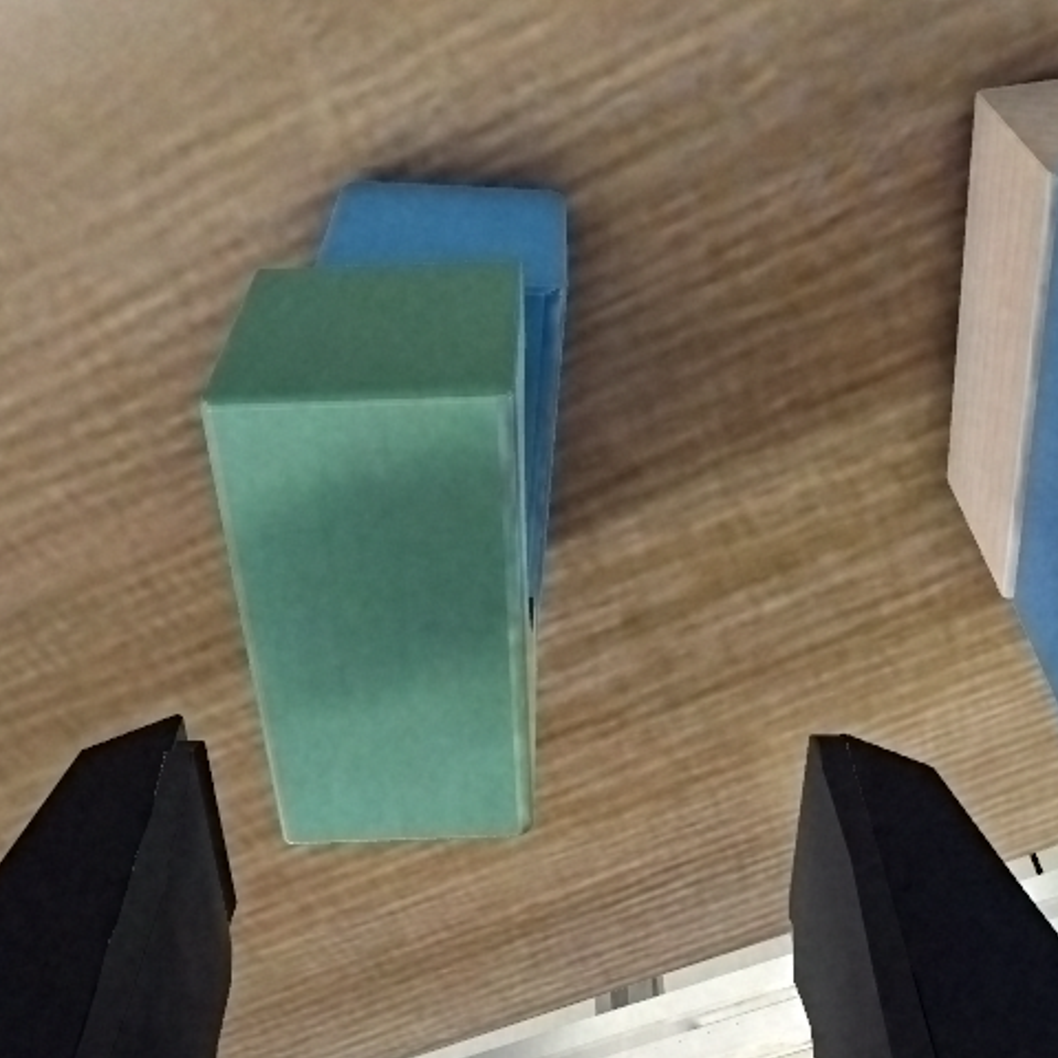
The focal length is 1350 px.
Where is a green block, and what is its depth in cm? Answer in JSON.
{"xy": [419, 433], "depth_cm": 12.9}
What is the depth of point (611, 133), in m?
0.175
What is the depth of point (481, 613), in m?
0.141
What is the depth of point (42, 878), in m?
0.101
